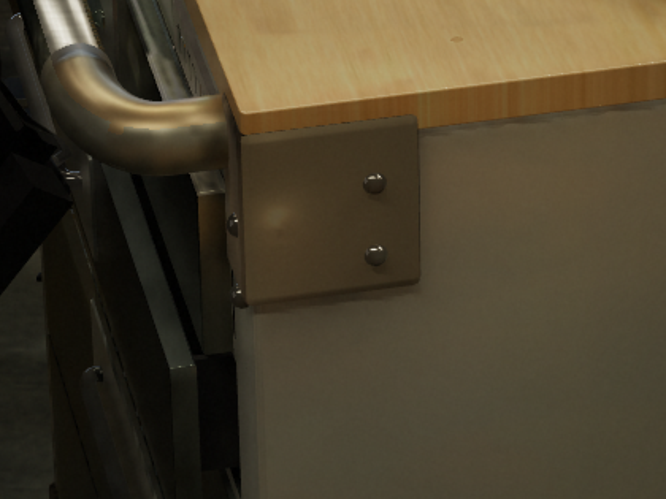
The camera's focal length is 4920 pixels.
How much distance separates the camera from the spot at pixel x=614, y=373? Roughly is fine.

~7 feet

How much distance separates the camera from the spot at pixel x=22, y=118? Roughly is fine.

~8 feet

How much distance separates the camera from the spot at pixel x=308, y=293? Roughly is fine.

~7 feet

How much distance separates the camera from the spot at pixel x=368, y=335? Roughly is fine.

~7 feet

